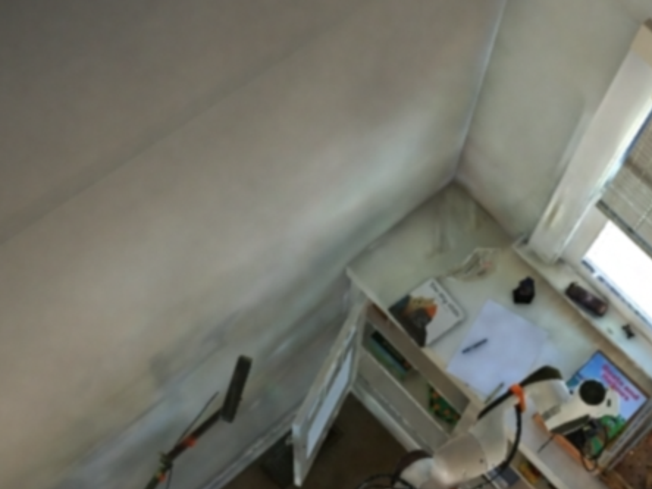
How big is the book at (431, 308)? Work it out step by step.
Real size ≈ 18.1 cm
Endpoints: (403, 330), (449, 296)
Size in pixels = √((449 - 403)² + (330 - 296)²) = 57 px
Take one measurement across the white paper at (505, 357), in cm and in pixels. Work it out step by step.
Real size ≈ 21.6 cm
Endpoints: (467, 334), (528, 370)
Size in pixels = √((528 - 467)² + (370 - 334)²) = 71 px
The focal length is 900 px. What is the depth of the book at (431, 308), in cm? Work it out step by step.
Distance from the camera = focal length · real size / size in pixels = 900 · 18.1 / 57 = 285.8 cm
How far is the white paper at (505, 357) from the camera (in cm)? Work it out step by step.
Distance from the camera = focal length · real size / size in pixels = 900 · 21.6 / 71 = 273.8 cm
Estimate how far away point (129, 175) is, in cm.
153.6
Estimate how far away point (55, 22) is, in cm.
115.4
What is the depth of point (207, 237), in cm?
192.6
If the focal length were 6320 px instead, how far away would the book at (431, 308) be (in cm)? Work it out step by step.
Distance from the camera = focal length · real size / size in pixels = 6320 · 18.1 / 57 = 2006.9 cm
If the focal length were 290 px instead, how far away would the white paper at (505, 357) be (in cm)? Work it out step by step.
Distance from the camera = focal length · real size / size in pixels = 290 · 21.6 / 71 = 88.2 cm
